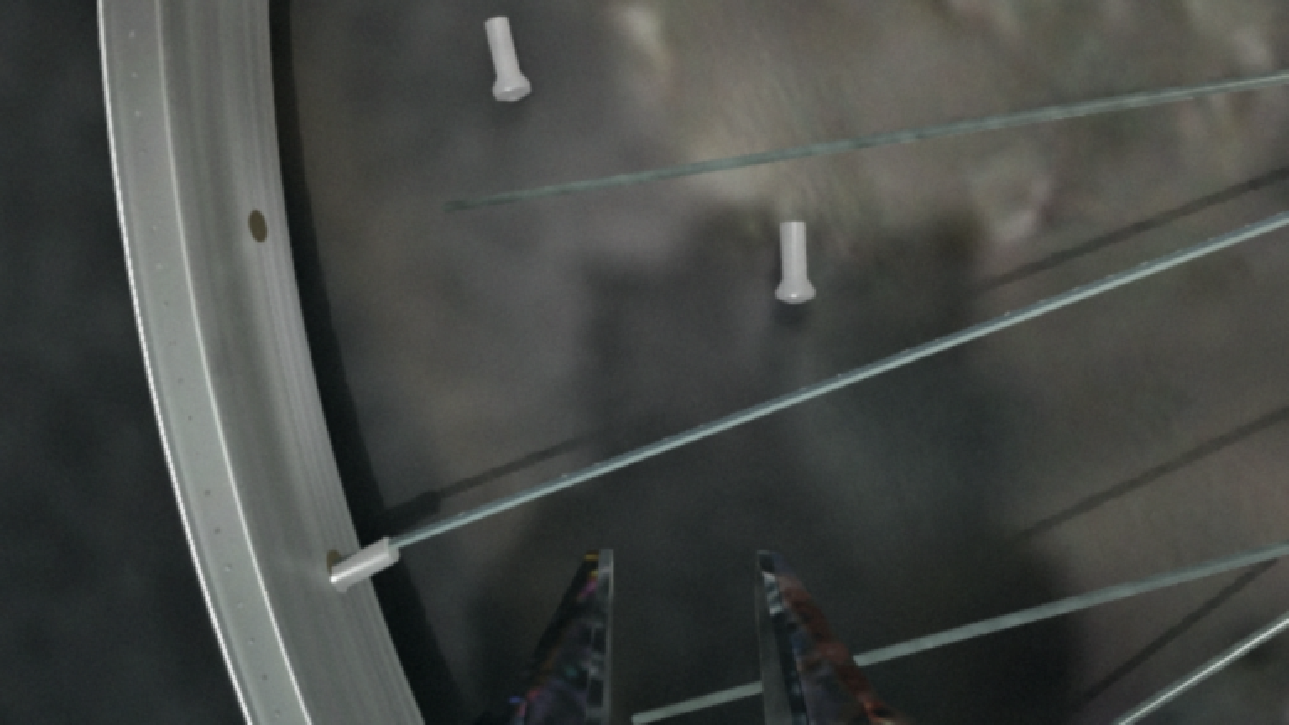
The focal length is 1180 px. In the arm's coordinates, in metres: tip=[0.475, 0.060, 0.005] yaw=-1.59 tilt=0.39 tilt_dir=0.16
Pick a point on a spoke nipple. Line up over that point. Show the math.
Spoke nipple: at (502, 51)
Where the gripper would land: (699, 450)
Gap right in the image ≈ -0.030 m
Gap up in the image ≈ 0.062 m
Image right, in the arm's axes = (cos(yaw), sin(yaw)) = (cos(-1.59), sin(-1.59)) = (-0.019, -1.000)
Image up, in the arm's axes = (-sin(yaw), cos(yaw)) = (1.000, -0.019)
Move = gap right × image right + gap up × image up = -0.030 × (-0.019, -1.000) + 0.062 × (1.000, -0.019) = (0.063, 0.029) m
Target = tip + move = (0.475, 0.060) + (0.063, 0.029) = (0.538, 0.089) m
Length of the move = √(0.063² + 0.029²) = 0.069 m
Lined up before moving (within 0.02 m)? 0.069 ≥ 0.02, so no
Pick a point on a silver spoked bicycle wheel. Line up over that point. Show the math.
Silver spoked bicycle wheel: at (210, 240)
Where the gripper would land: (699, 450)
Gap right in the image ≈ -0.066 m
Gap up in the image ≈ 0.034 m
Image right, in the arm's axes = (cos(yaw), sin(yaw)) = (cos(-1.59), sin(-1.59)) = (-0.019, -1.000)
Image up, in the arm's axes = (-sin(yaw), cos(yaw)) = (1.000, -0.019)
Move = gap right × image right + gap up × image up = -0.066 × (-0.019, -1.000) + 0.034 × (1.000, -0.019) = (0.035, 0.065) m
Target = tip + move = (0.475, 0.060) + (0.035, 0.065) = (0.510, 0.125) m
Length of the move = √(0.035² + 0.065²) = 0.074 m
Lined up before moving (within 0.02 m)? 0.074 ≥ 0.02, so no
